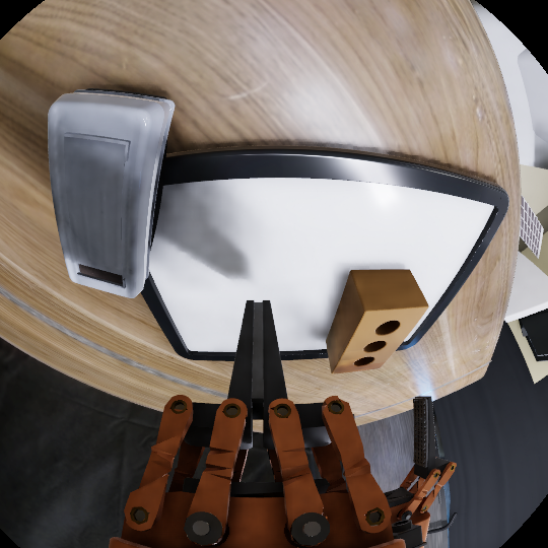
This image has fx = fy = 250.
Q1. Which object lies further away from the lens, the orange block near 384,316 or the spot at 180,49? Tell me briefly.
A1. The orange block near 384,316 is further.

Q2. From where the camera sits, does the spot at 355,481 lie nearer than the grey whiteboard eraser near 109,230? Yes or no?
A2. Yes

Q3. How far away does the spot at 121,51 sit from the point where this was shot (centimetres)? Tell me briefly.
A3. It's roughly 6.5 cm from the lens.

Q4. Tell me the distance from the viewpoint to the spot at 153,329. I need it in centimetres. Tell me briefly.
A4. 22.5 cm.

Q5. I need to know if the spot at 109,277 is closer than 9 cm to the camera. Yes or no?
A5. No

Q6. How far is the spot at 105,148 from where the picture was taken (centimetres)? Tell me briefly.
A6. The spot at 105,148 sits about 6.8 cm away.

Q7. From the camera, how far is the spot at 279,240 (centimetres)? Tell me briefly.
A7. Roughly 14.8 cm.

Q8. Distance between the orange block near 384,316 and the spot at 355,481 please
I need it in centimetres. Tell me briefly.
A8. My estimate is 11.2 cm.

